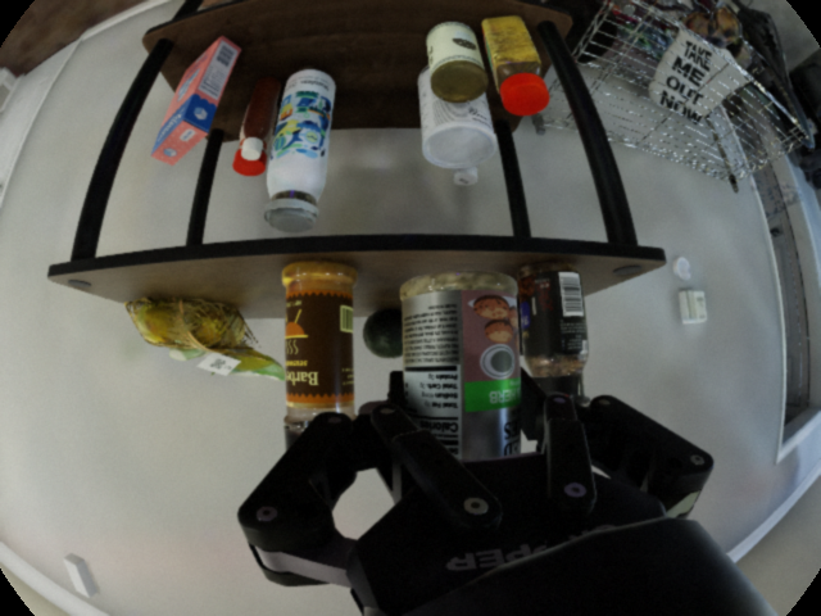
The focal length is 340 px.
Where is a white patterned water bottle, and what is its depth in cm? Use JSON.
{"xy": [309, 93], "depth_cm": 37.5}
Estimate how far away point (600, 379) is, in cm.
63.5
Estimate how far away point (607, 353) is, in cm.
64.4
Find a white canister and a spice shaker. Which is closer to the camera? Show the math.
White canister: at (430, 103), depth ~ 39.4 cm
Spice shaker: at (317, 392), depth ~ 20.6 cm
Depths: 20.6 < 39.4
Closer to the camera: spice shaker
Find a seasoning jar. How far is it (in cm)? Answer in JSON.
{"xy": [554, 284], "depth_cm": 22.6}
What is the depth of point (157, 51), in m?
0.257
